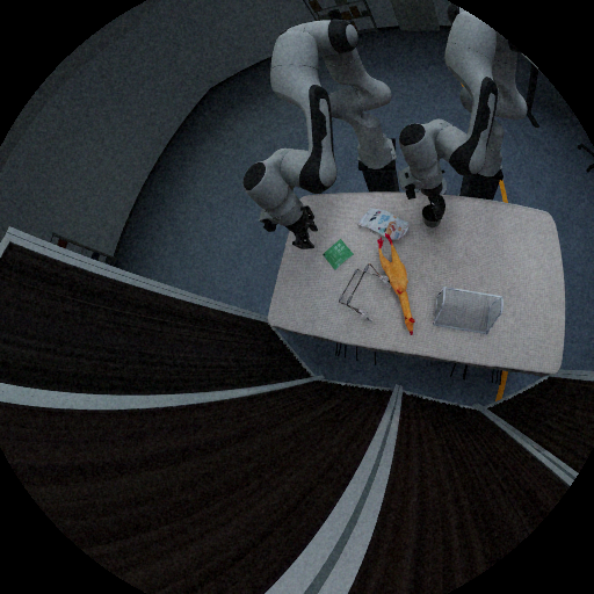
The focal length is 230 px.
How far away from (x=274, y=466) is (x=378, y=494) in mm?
187

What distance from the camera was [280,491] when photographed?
0.799ft

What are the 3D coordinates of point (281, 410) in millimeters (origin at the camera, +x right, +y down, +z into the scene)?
(-51, 366, 679)

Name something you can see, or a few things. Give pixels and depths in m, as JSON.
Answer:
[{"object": "white toy goal", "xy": [465, 306], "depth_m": 0.527}, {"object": "white snack bag", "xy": [392, 222], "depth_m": 0.763}, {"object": "silver wire stand", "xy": [366, 314], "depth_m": 0.732}, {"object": "orange rubber chicken", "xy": [399, 269], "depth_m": 0.692}, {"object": "green packet", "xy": [338, 258], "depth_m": 0.865}]

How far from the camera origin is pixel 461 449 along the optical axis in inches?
16.24

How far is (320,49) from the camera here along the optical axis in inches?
12.48

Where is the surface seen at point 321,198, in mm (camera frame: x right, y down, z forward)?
(114, -447, 976)

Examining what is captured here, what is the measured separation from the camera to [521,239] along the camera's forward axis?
539 mm

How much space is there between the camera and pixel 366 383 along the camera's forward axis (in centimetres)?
136.8

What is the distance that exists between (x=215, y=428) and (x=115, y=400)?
24.7 centimetres

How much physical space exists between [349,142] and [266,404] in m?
2.332

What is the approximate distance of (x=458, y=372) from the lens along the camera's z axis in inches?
43.65

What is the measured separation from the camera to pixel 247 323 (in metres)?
1.396

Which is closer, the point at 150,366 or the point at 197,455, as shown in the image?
the point at 197,455

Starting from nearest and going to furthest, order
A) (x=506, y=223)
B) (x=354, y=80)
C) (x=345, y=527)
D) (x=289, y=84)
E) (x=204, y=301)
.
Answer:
(x=345, y=527) < (x=289, y=84) < (x=354, y=80) < (x=506, y=223) < (x=204, y=301)

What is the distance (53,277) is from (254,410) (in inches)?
30.74

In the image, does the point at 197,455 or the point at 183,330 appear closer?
the point at 197,455

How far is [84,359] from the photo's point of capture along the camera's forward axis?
0.379 metres
